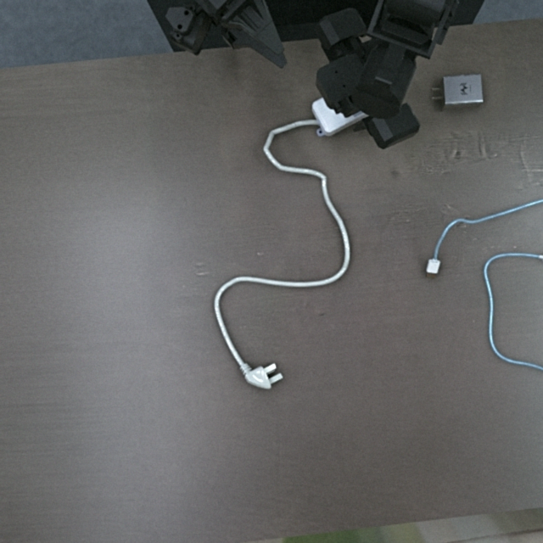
What's the spatial distance between the silver charger adapter at (471, 95) and the light blue usb charging cable at (432, 268)?
approx. 24.8 cm

For the log: distance between the point at (345, 464) and the power strip cord at (342, 227)?
approx. 33.1 cm

In this photo, does the power strip cord at (342, 227) lie less than 50 cm from the point the shot was taken from? Reply YES or NO.
NO

Find the distance between the silver charger adapter at (471, 95) and the camera.
approx. 99.9 cm

Estimate the distance between the camera and the light blue usb charging cable at (432, 268).
approx. 99.4 cm

How far off is the point at (221, 129) from the point at (276, 305)?
approx. 26.9 cm

What distance separates the point at (534, 83) from the camera?
approx. 102.2 cm

What's the depth to the point at (2, 494)?
approx. 102.7 cm

